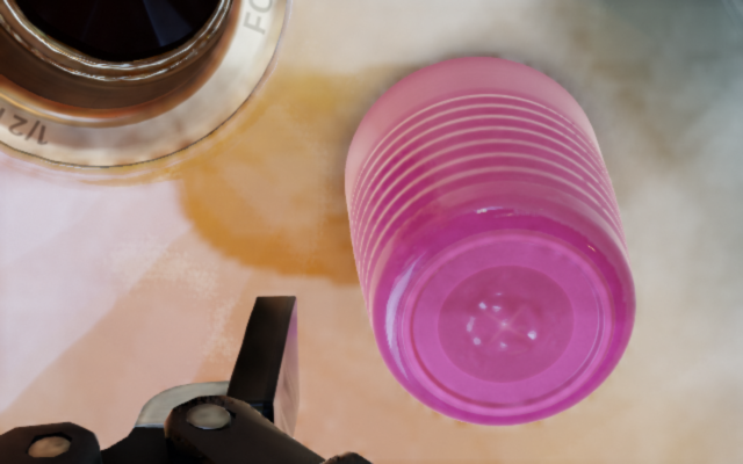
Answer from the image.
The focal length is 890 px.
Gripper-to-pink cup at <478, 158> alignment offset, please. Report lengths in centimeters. Left: 0.5cm / up: 2.2cm
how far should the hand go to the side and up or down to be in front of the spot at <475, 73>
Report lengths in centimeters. Left: 0.1cm / up: 3.2cm
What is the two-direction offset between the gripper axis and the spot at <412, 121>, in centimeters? Left: 1.8cm / up: 2.3cm
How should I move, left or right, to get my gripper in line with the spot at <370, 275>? Left
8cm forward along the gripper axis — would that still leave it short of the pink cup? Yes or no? No
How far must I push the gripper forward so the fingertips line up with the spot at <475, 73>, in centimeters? 8.3cm
